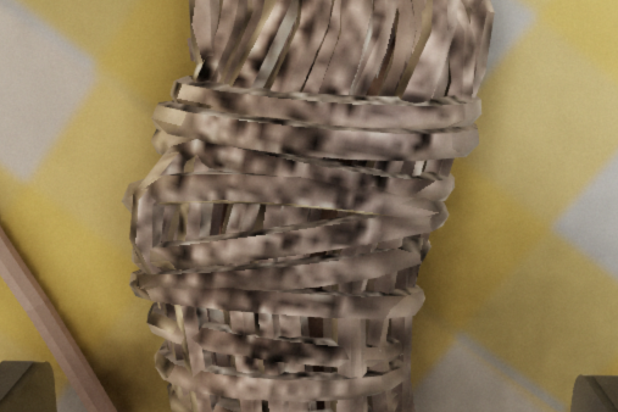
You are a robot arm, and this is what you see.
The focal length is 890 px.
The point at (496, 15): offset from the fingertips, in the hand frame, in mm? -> right by 32 mm; up by 64 mm; forward by 25 mm
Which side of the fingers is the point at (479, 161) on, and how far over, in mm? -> right by 31 mm
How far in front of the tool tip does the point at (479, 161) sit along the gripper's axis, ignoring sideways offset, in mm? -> 25 mm
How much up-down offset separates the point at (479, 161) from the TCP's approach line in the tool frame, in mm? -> up by 38 mm
